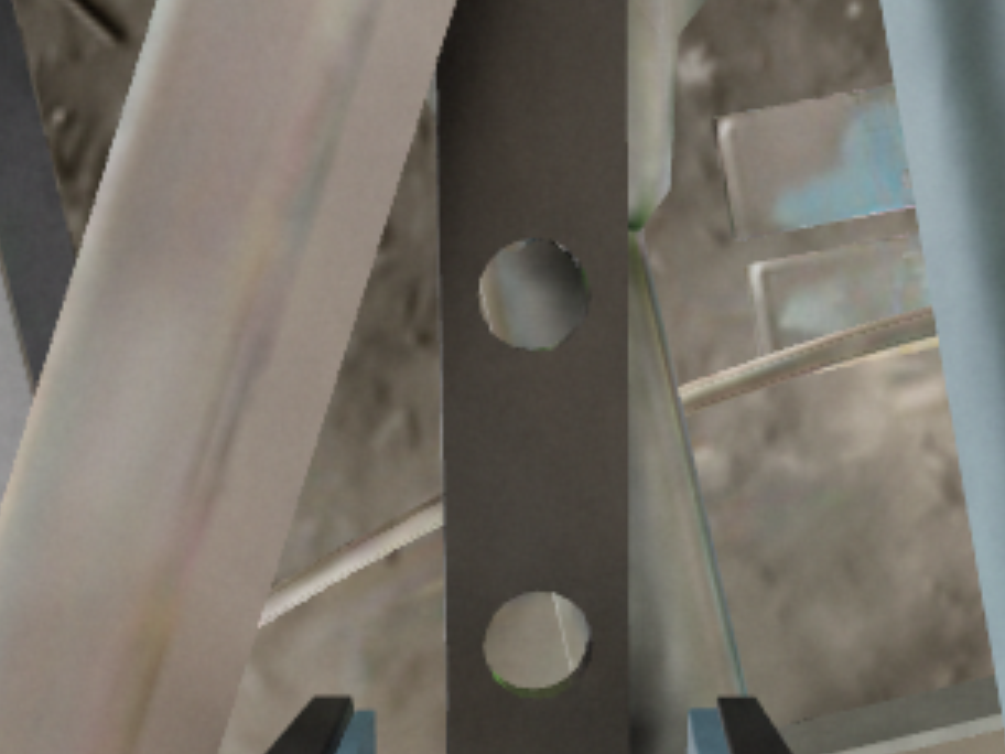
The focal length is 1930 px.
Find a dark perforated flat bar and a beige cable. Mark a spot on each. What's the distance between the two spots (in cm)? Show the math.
Dark perforated flat bar: pixel (504, 163), depth ~ 19.3 cm
Beige cable: pixel (762, 368), depth ~ 77.6 cm
Offset in the image plane ~ 8.3 cm
Depth offset = 77.6 - 19.3 = 58.3 cm
Straight-line distance = sqrt(offset in the image plane**2 + depth offset**2) = sqrt(8.3**2 + 58.3**2) = 58.9 cm
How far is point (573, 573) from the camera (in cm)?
20.0
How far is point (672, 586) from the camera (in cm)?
20.9
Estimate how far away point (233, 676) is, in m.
0.185
